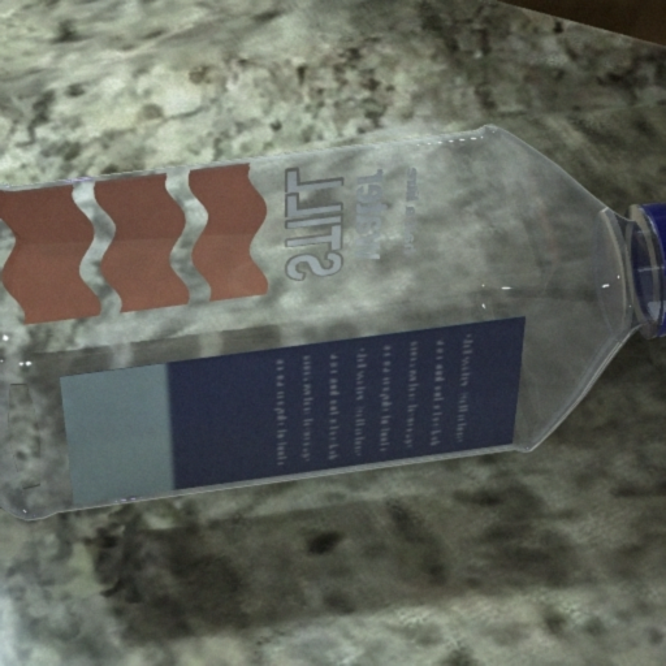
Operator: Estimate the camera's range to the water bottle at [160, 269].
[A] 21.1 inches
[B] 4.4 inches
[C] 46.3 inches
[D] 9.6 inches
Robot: A
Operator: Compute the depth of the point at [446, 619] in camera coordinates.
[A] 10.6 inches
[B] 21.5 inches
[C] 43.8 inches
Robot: B
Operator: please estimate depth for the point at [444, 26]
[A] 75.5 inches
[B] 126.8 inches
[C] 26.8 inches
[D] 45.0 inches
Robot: C
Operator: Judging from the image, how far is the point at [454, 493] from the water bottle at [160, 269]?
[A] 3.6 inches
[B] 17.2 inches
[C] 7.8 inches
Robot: A
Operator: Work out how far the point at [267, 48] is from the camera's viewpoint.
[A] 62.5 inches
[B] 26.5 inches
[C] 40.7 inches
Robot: B
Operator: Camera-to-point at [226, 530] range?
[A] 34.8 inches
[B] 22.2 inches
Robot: B
